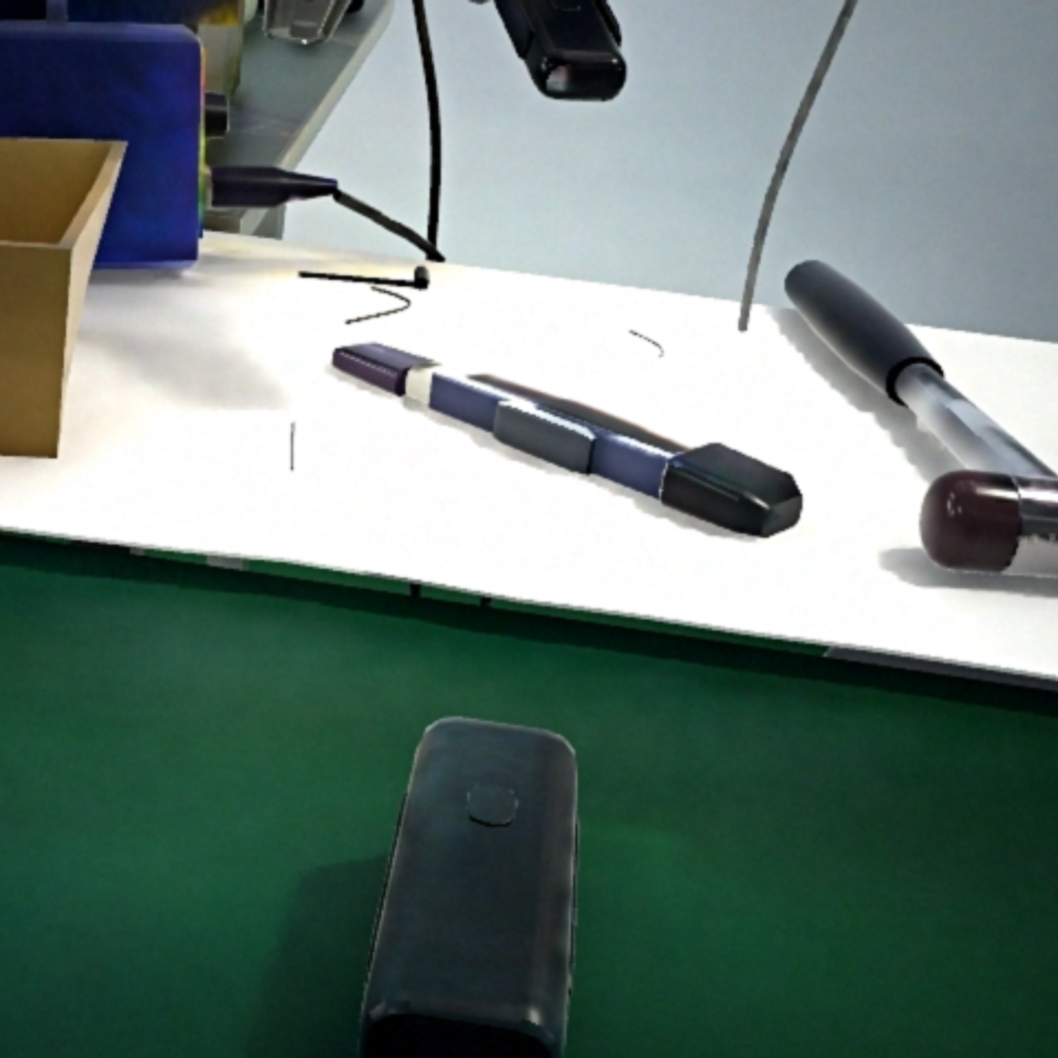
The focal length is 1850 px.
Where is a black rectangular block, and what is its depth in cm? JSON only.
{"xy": [492, 984], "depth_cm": 28.2}
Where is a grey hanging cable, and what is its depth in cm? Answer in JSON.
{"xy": [750, 272], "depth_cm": 55.8}
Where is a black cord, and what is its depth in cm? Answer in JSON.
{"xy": [435, 254], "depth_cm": 78.0}
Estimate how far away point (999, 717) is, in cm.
45.7
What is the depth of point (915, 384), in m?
0.620
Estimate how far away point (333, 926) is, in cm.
34.9
